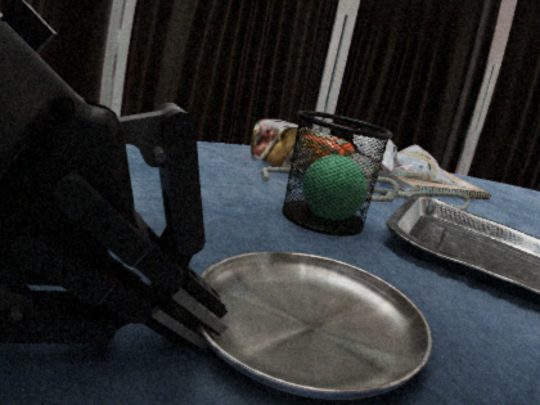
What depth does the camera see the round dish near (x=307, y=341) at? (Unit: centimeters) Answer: 22.1 centimetres
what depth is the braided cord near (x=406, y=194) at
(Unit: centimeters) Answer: 54.9 centimetres
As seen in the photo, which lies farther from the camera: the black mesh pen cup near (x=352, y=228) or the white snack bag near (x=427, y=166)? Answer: The white snack bag
